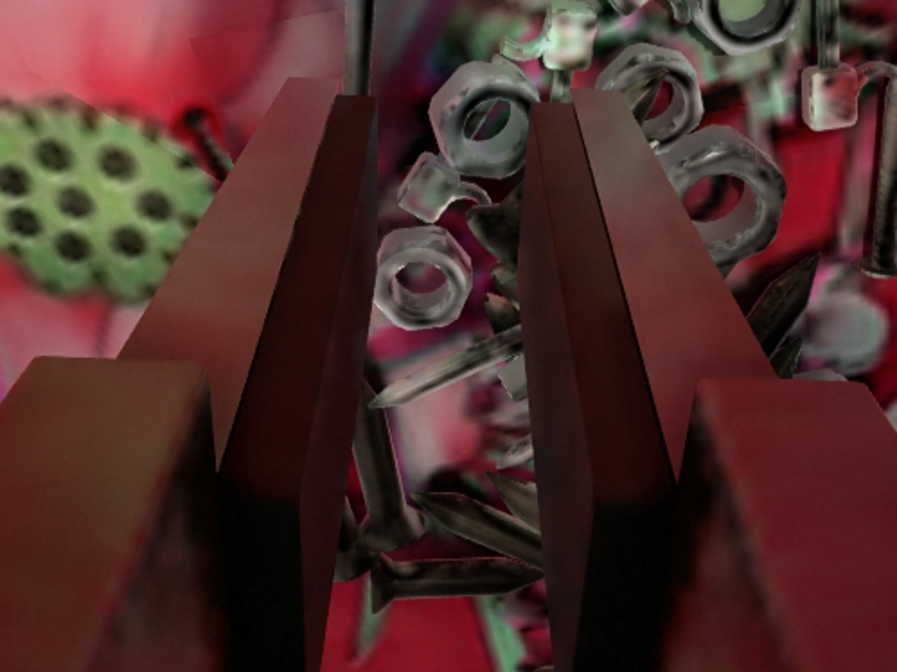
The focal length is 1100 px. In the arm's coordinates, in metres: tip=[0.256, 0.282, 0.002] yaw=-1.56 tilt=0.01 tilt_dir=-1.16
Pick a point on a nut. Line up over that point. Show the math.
Nut: at (453, 108)
Going straight down, the gripper lands at: (450, 115)
Gap right in the image ≈ 0.000 m
Gap up in the image ≈ 0.000 m
Image right, in the arm's axes = (cos(yaw), sin(yaw)) = (cos(-1.56), sin(-1.56)) = (0.011, -1.000)
Image up, in the arm's axes = (-sin(yaw), cos(yaw)) = (1.000, 0.011)
Move = gap right * image right + gap up * image up = 0.000 * (0.011, -1.000) + 0.000 * (1.000, 0.011) = (0.000, 0.000) m
Target = tip + move = (0.256, 0.282) + (0.000, 0.000) = (0.256, 0.282) m
Distance to move = sqrt(0.000^2 + 0.000^2) = 0.000 m
Lined up to begin with (within 0.02 m)? 0.000 < 0.02, so yes
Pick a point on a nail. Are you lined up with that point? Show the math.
Nail: at (351, 81)
Going straight down, the gripper lands at: (450, 115)
Gap right in the image ≈ -0.010 m
Gap up in the image ≈ 0.001 m
Image right, in the arm's axes = (cos(yaw), sin(yaw)) = (cos(-1.56), sin(-1.56)) = (0.011, -1.000)
Image up, in the arm's axes = (-sin(yaw), cos(yaw)) = (1.000, 0.011)
Move = gap right * image right + gap up * image up = -0.010 * (0.011, -1.000) + 0.001 * (1.000, 0.011) = (0.001, 0.010) m
Target = tip + move = (0.256, 0.282) + (0.001, 0.010) = (0.257, 0.292) m
Distance to move = sqrt(0.001^2 + 0.010^2) = 0.010 m
Lined up (within 0.02 m)? 0.010 < 0.02, so yes
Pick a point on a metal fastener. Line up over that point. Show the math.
Metal fastener: at (752, 35)
Going straight down, the gripper lands at: (450, 115)
Gap right in the image ≈ 0.027 m
Gap up in the image ≈ 0.007 m
Image right, in the arm's axes = (cos(yaw), sin(yaw)) = (cos(-1.56), sin(-1.56)) = (0.011, -1.000)
Image up, in the arm's axes = (-sin(yaw), cos(yaw)) = (1.000, 0.011)
Move = gap right * image right + gap up * image up = 0.027 * (0.011, -1.000) + 0.007 * (1.000, 0.011) = (0.007, -0.027) m
Target = tip + move = (0.256, 0.282) + (0.007, -0.027) = (0.263, 0.255) m
Distance to move = sqrt(0.007^2 + (-0.027)^2) = 0.028 m
Lined up to begin with (within 0.02 m)? 0.028 >= 0.02, so no
